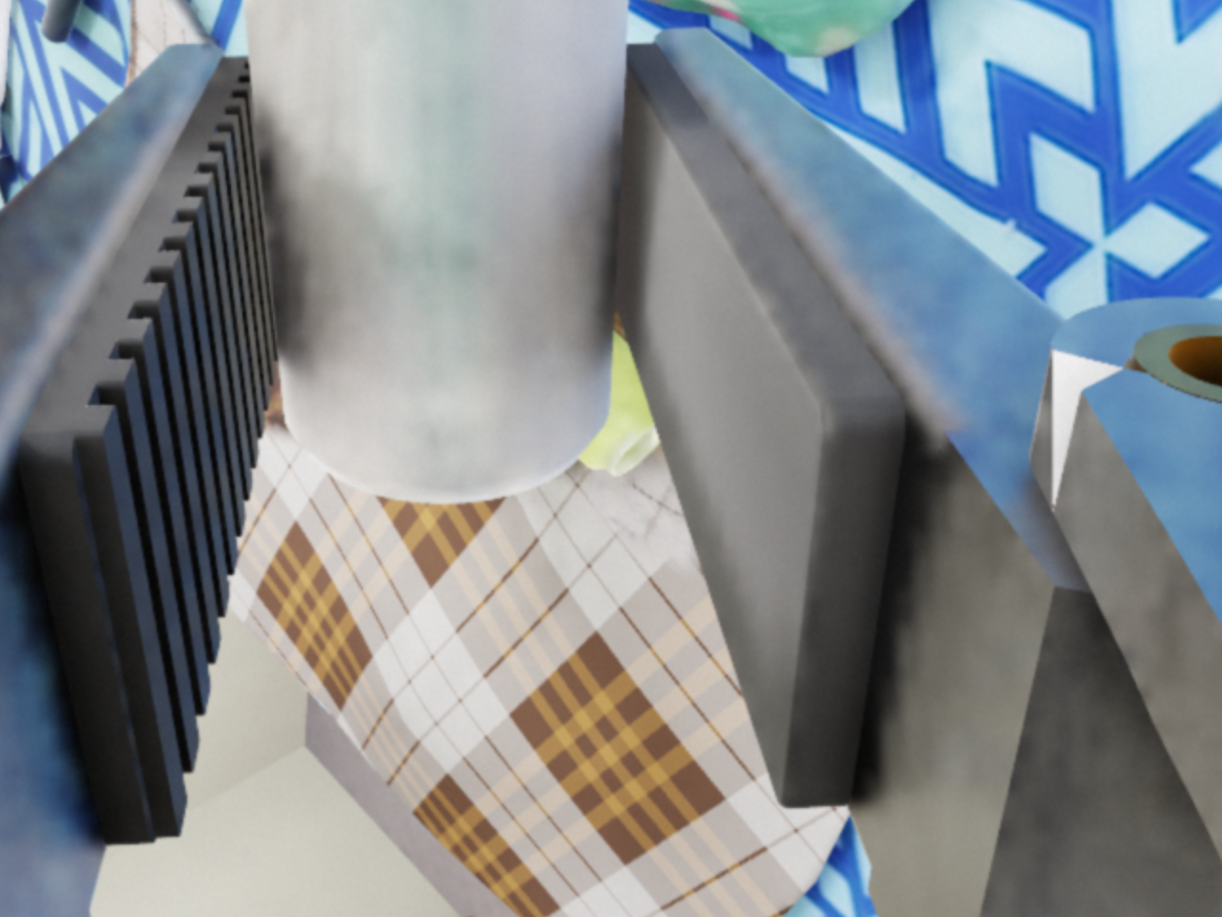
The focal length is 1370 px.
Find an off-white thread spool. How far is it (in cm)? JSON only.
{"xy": [503, 199], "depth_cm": 8.8}
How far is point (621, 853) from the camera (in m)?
0.37
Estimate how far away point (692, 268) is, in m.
0.08
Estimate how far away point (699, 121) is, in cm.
8.4
